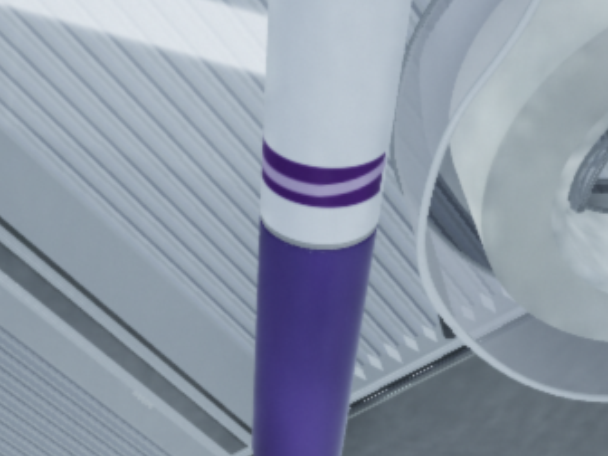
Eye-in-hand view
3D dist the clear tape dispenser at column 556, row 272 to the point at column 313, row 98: 1.3 inches
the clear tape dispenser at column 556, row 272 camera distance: 3.8 inches
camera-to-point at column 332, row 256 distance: 4.0 inches
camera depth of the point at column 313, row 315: 4.2 inches
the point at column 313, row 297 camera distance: 4.2 inches
